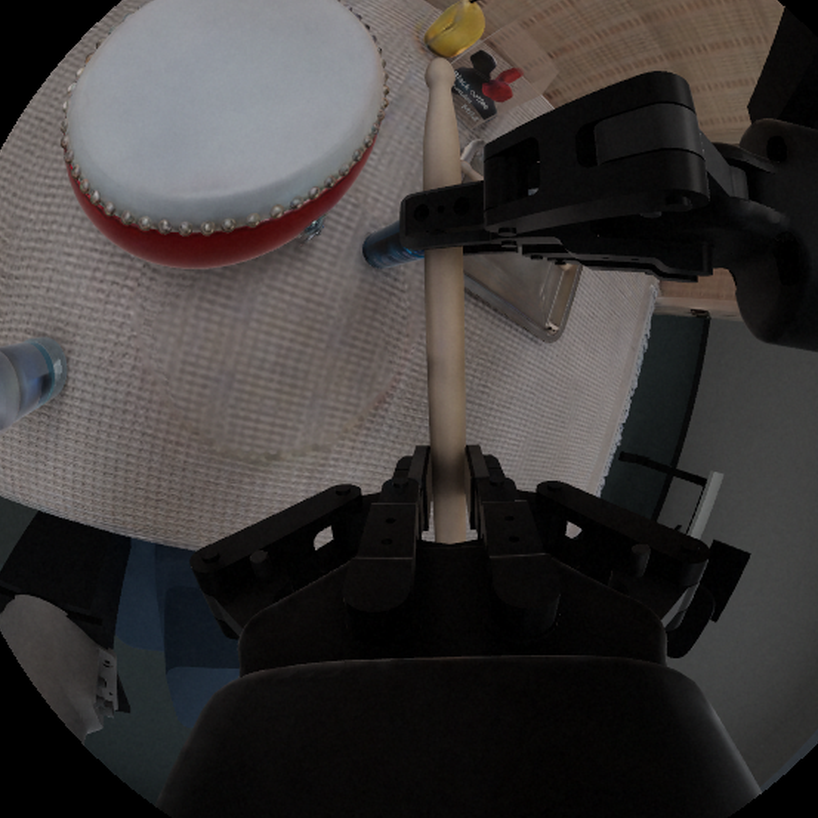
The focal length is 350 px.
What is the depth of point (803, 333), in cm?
6.1
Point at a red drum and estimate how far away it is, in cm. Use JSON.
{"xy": [284, 111], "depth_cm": 14.1}
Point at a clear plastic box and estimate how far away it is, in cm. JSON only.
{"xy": [530, 70], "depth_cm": 24.5}
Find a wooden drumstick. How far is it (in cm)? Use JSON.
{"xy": [437, 280], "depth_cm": 12.8}
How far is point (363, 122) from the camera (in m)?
0.170
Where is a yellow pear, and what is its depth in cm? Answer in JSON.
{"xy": [466, 22], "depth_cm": 23.5}
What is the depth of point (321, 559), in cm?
9.7
